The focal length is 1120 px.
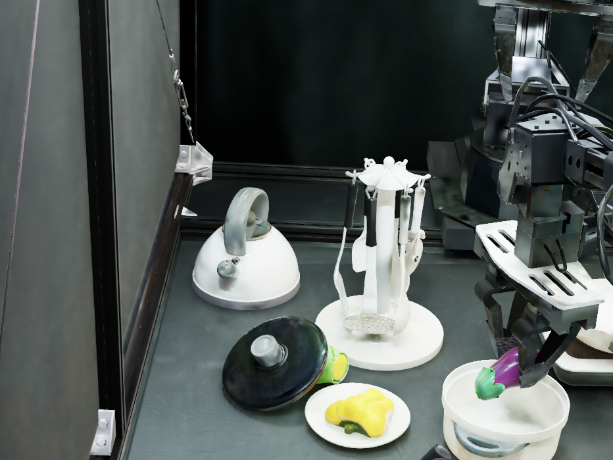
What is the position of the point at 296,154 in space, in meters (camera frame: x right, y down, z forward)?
(-0.015, -0.107, 1.597)

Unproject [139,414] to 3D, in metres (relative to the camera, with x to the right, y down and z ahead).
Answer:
(-0.161, 0.177, 1.078)

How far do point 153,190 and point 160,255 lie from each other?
0.265 feet

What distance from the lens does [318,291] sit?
4.253 ft

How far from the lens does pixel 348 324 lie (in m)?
1.157

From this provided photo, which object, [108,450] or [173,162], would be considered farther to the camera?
[173,162]

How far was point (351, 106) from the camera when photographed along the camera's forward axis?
5.096ft

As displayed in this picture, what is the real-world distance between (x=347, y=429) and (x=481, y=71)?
68.0 cm

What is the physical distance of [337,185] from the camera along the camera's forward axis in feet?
5.115

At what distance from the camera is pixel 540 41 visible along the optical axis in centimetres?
136.3

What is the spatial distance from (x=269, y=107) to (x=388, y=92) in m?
0.165

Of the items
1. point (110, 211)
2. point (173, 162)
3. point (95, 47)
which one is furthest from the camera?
point (173, 162)

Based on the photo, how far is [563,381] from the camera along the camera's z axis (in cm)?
113.6

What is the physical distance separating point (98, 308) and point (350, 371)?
1.023ft

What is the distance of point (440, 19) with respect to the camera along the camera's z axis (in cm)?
150.9

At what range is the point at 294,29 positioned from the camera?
147.7 centimetres

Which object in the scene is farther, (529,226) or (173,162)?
(173,162)
